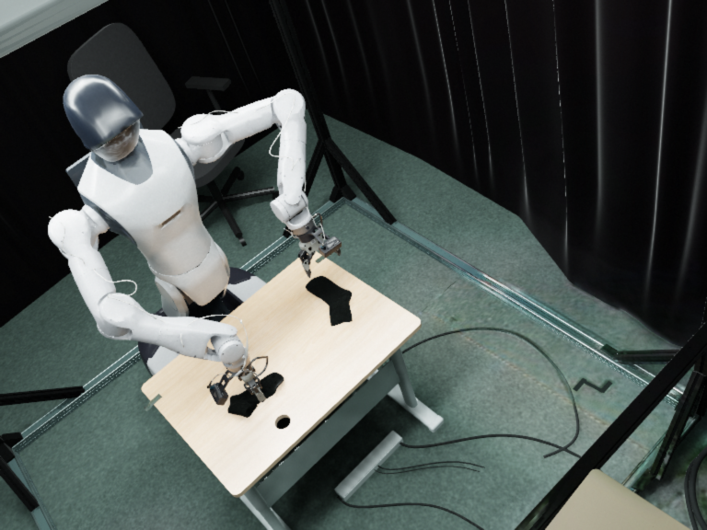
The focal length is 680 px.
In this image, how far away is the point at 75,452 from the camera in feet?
9.95

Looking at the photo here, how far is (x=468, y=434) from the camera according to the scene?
2612 millimetres

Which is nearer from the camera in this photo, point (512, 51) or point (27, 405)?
point (512, 51)

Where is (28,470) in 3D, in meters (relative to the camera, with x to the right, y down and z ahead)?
(-1.436, 0.911, 3.028)

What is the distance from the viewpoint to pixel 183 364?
2.35m

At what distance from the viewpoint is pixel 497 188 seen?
332.1cm

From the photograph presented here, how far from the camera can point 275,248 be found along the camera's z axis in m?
3.54

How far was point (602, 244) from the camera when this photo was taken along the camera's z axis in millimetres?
2652

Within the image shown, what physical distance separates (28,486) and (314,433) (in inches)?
55.28

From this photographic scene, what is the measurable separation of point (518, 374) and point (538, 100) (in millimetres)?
1077

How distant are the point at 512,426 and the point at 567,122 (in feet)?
3.73

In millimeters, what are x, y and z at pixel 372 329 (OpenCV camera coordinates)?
(62, 214, 2255)

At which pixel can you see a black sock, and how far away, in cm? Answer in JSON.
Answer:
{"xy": [340, 310], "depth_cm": 234.1}

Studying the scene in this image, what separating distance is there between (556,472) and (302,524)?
944mm

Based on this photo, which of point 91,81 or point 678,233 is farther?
point 678,233

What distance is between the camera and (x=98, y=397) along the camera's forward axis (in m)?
3.22

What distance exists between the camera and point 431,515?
2436mm

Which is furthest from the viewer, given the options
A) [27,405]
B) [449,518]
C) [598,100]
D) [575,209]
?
[27,405]
